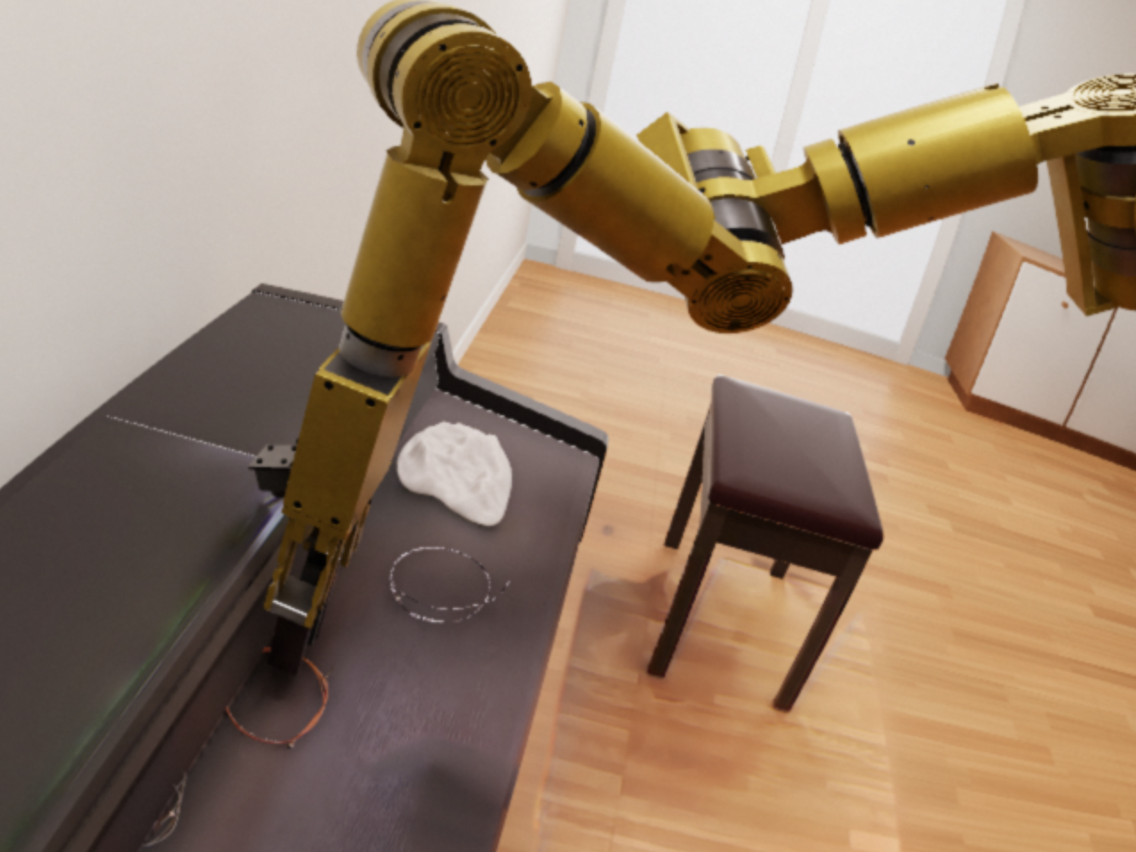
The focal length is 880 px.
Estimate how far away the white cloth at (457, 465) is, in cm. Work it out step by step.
Actual size ≈ 11.0 cm
Opposite edges: (408, 441), (509, 491)
Size in pixels = √((509 − 408)² + (491 − 441)²) = 113 px
Distance from the camera = focal length × actual size / size in pixels = 880 × 11.0 / 113 = 85.7 cm
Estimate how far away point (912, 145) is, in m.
0.493
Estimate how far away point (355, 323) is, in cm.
43.1
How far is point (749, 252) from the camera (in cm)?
53.1
